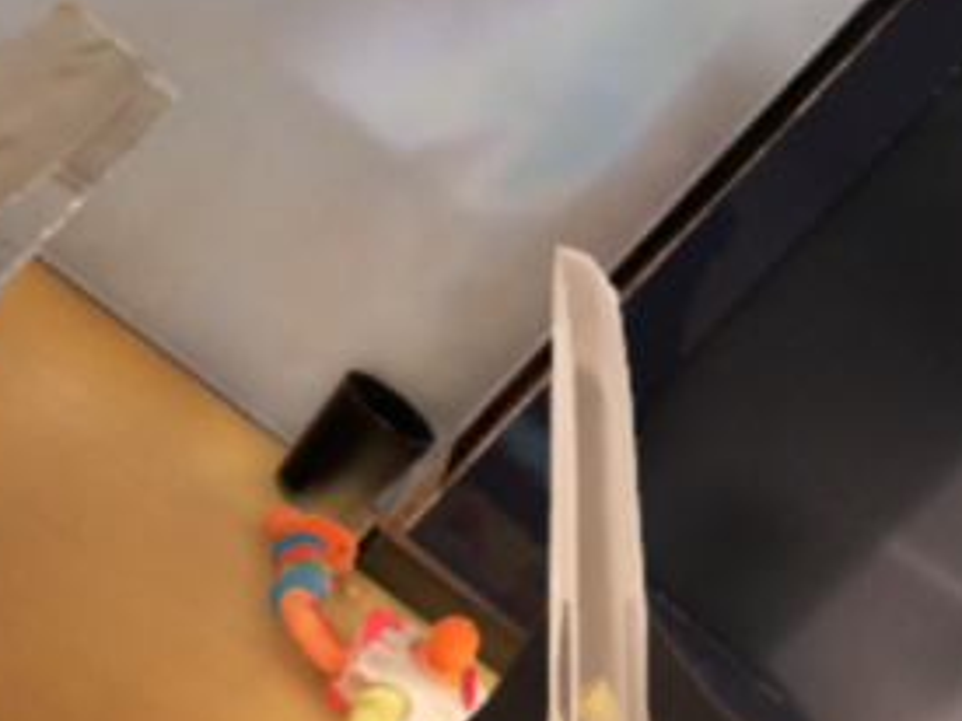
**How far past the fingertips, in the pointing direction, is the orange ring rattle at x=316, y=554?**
About 0.188 m

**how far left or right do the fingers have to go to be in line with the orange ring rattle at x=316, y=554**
Left: 0.151 m

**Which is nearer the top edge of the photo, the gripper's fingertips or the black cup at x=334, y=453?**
The black cup at x=334, y=453

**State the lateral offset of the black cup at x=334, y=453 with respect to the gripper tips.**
Left: 0.166 m

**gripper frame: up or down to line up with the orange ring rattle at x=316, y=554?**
Down

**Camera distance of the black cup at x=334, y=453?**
About 0.390 m

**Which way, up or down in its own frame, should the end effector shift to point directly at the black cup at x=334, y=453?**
Down

